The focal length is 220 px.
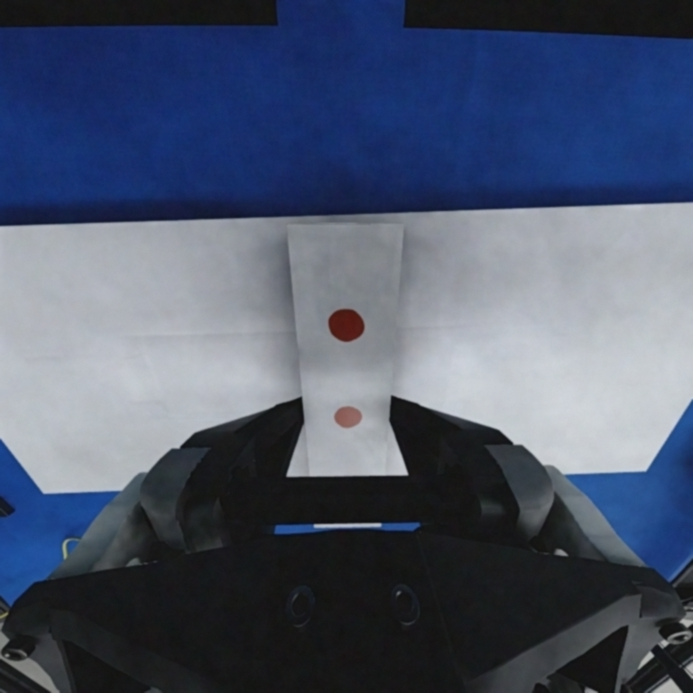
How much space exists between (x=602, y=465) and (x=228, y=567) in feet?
1.031

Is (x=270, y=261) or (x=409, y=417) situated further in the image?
(x=270, y=261)

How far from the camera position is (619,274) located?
14.4cm

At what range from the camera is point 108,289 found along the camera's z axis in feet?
0.467

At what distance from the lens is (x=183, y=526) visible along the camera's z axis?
0.066m

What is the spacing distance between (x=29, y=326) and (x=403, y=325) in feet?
0.836

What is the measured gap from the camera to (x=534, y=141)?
13.2 cm

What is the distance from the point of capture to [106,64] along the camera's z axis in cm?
11.7

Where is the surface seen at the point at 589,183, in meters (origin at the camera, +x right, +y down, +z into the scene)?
(0.153, -0.103, 0.140)

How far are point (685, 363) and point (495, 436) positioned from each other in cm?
21.9

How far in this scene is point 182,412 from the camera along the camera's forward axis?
17.8 centimetres

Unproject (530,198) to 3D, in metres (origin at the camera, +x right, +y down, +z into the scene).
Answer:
(0.118, -0.095, 0.142)

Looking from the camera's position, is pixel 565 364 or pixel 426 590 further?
pixel 565 364

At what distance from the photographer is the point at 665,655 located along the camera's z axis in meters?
0.288

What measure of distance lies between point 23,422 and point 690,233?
1.609 feet

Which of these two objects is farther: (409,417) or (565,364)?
(565,364)

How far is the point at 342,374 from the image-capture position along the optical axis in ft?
0.427

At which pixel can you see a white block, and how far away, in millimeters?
(346,392), 134 millimeters
